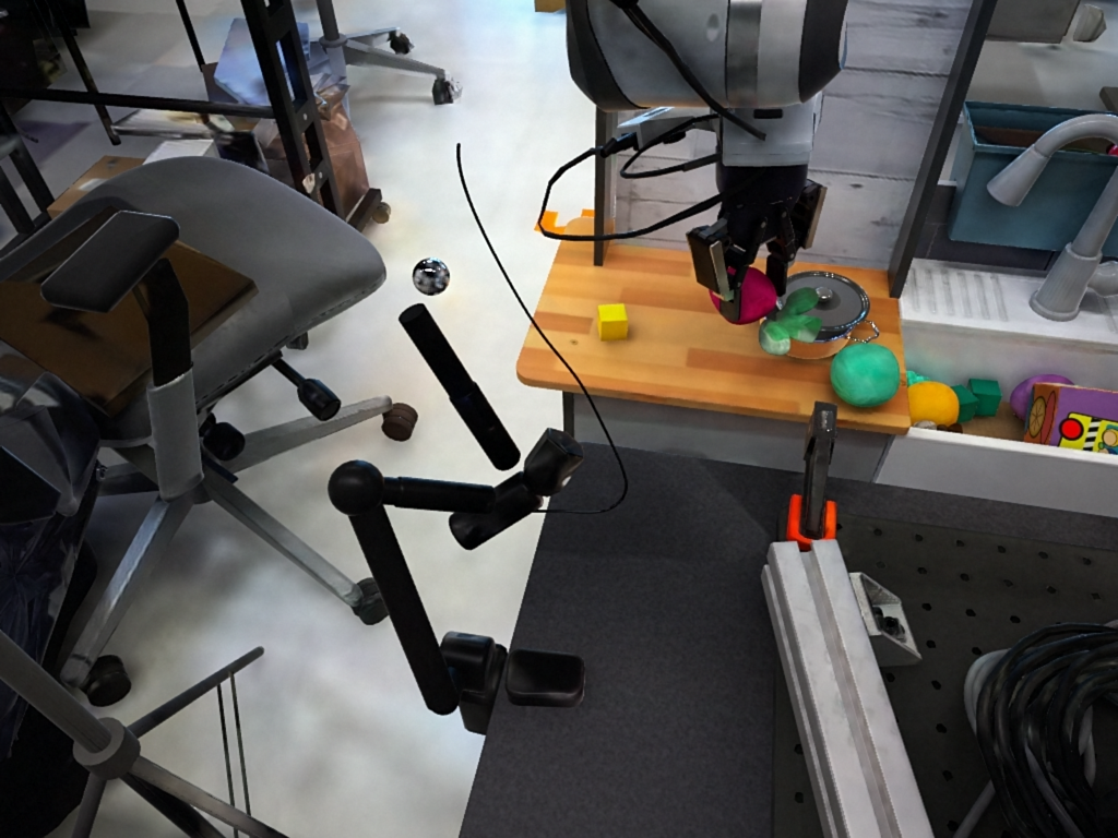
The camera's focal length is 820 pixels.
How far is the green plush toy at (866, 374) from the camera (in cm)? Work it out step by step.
Physical size ≈ 6.3 cm
Edges: (831, 374), (900, 374)
Size in the image = 900 − 831 = 69 px
Distance = focal length × physical size / size in the image = 820 × 6.3 / 69 = 74.9 cm
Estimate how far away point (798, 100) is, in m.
0.53
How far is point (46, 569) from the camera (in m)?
0.95
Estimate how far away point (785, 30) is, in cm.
49.2
